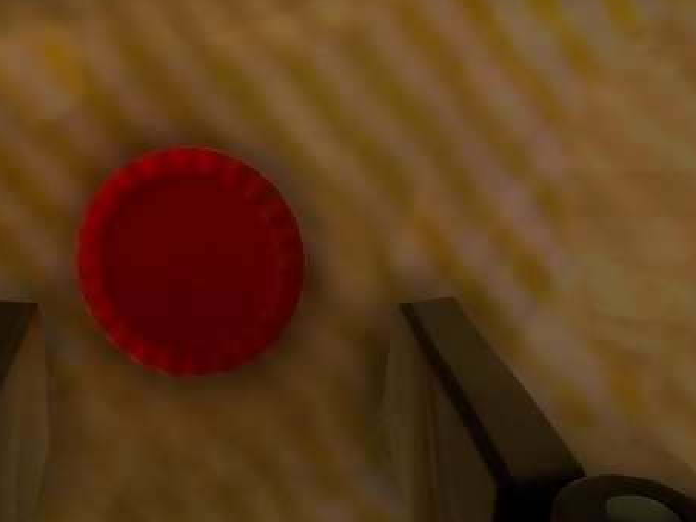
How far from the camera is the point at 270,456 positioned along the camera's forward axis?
0.12 m

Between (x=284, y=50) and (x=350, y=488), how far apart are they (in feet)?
0.21

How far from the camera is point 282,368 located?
4.91 inches

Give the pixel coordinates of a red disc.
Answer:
(207, 242)

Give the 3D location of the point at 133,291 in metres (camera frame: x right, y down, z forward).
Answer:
(-0.030, 0.004, 0.114)

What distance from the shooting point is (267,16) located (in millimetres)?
117

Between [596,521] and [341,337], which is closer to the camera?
[596,521]

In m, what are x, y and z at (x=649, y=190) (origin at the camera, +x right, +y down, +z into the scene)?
(0.043, -0.010, 0.133)

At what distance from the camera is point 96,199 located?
0.11 meters

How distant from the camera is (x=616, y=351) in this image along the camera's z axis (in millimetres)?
132

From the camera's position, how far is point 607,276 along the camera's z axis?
132mm

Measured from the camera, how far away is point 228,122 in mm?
118

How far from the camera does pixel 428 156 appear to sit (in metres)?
0.13

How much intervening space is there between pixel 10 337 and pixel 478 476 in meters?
0.05

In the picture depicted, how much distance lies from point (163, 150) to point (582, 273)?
0.212 ft

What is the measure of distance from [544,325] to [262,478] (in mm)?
48
